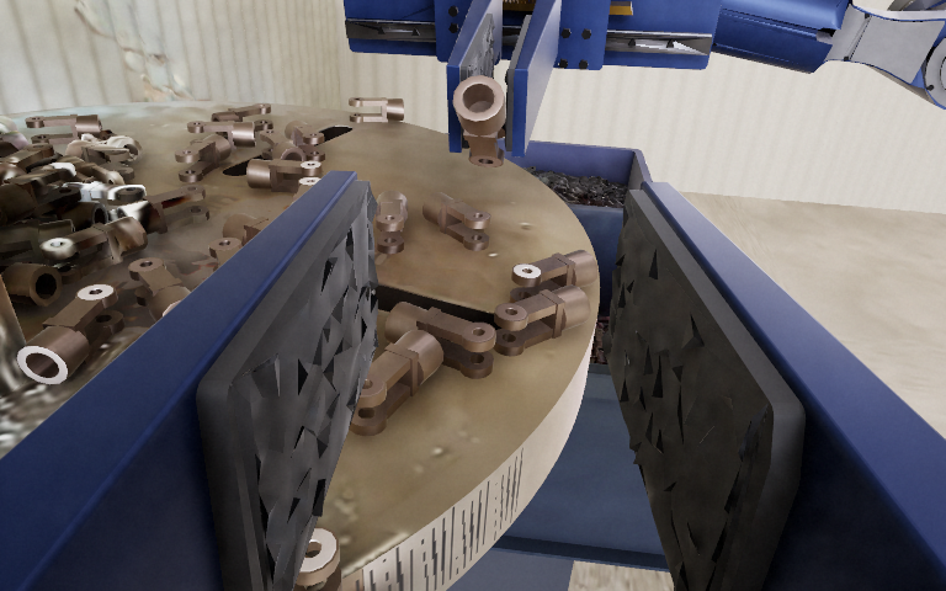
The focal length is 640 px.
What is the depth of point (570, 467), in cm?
51.5
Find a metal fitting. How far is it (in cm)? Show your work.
Position in the image: (489, 105)
Edges: (459, 121), (504, 121)
Size in the image = 504 − 459 = 45 px
Real size ≈ 1.2 cm
Distance from the camera = focal length × real size ÷ size in the image = 640 × 1.2 ÷ 45 = 17.1 cm
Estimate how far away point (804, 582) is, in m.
0.04
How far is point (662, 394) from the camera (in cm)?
6.4
